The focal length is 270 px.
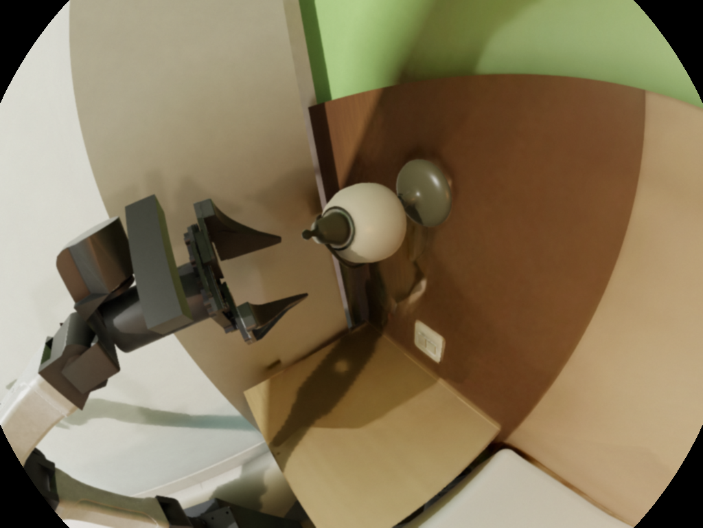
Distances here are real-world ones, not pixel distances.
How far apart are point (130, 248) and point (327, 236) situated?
0.20 metres

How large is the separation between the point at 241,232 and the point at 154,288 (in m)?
0.14

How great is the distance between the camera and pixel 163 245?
138mm

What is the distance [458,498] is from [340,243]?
1.682 ft

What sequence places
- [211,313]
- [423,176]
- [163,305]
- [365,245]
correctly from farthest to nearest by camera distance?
[423,176] > [365,245] > [211,313] > [163,305]

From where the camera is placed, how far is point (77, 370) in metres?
0.12

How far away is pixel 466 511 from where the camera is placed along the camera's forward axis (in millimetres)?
303

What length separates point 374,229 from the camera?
0.31 metres

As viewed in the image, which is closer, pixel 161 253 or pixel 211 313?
pixel 161 253

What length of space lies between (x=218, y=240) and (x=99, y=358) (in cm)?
16.5

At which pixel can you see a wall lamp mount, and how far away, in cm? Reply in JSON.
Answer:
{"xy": [428, 194], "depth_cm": 35.6}

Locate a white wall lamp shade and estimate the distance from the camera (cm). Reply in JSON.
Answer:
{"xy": [371, 212], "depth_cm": 30.5}

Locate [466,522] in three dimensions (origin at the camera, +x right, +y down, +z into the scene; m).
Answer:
(0.206, 0.464, 0.283)

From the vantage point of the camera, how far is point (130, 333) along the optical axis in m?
0.17

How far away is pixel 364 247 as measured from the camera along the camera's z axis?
316 millimetres

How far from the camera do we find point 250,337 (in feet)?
0.73

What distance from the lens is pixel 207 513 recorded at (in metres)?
0.32

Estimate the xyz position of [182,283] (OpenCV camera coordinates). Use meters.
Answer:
(-0.144, 0.017, 0.196)

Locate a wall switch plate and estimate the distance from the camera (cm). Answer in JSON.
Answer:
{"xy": [418, 326], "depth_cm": 55.2}

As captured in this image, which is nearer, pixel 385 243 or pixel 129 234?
pixel 129 234
